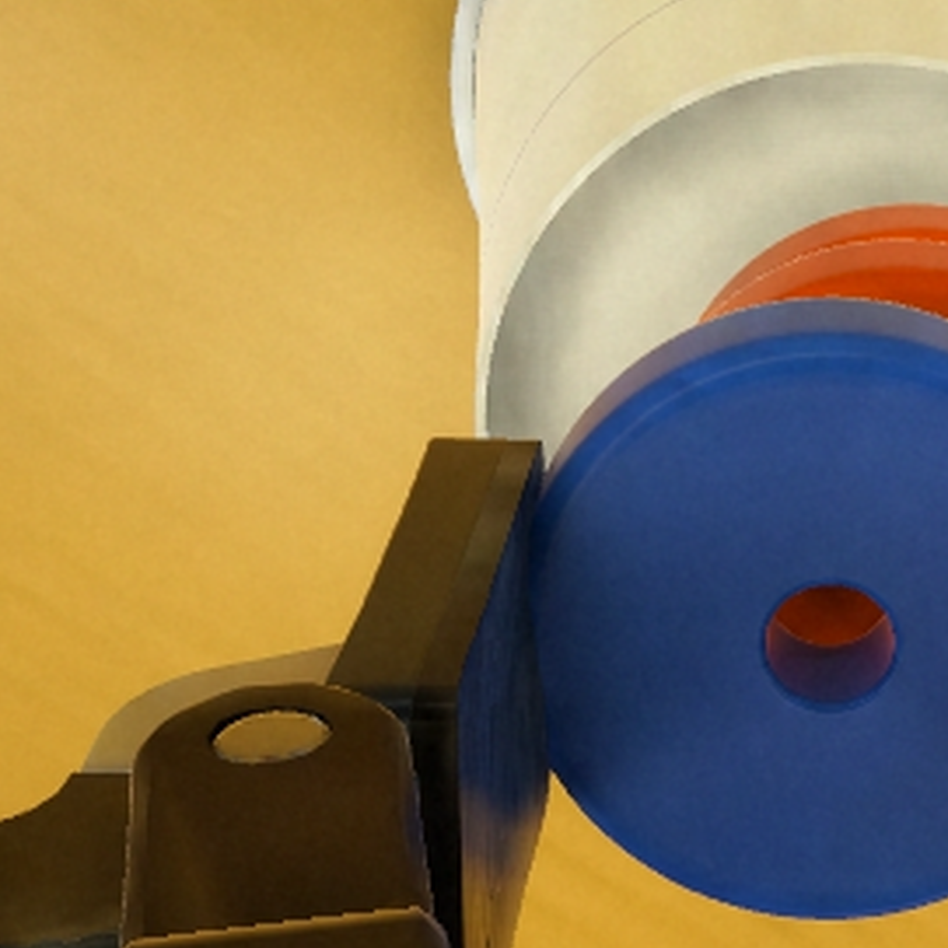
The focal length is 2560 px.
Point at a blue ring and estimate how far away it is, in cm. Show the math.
Pixel: (774, 463)
Edges: (823, 298), (823, 920)
Span in pixels = 920 − 298 = 622 px
Physical span ≈ 3.8 cm
Depth = focal length × physical span ÷ span in pixels = 2560 × 3.8 ÷ 622 = 15.6 cm
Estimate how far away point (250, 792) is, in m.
0.107
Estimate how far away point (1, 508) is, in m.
0.316
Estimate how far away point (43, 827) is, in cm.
11.5
